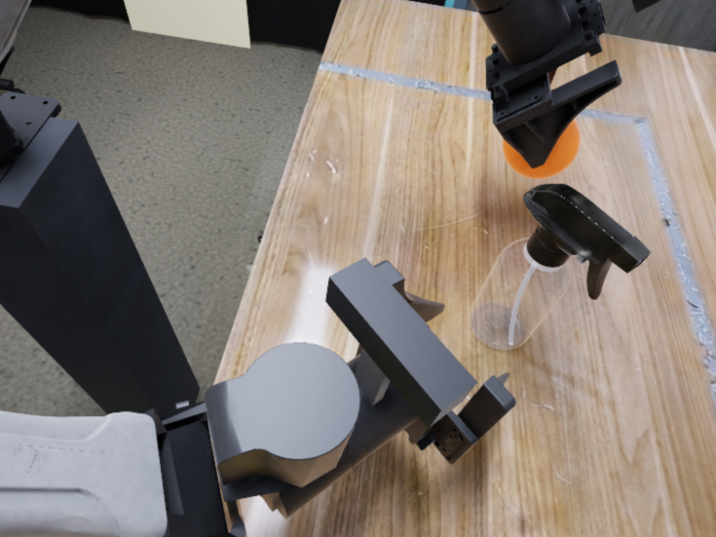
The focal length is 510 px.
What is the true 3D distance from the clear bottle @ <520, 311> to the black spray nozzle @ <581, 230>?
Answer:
approx 0.094 m
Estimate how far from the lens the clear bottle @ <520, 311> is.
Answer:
About 0.412 m.
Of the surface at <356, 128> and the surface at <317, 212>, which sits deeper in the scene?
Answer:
The surface at <356, 128> is deeper.
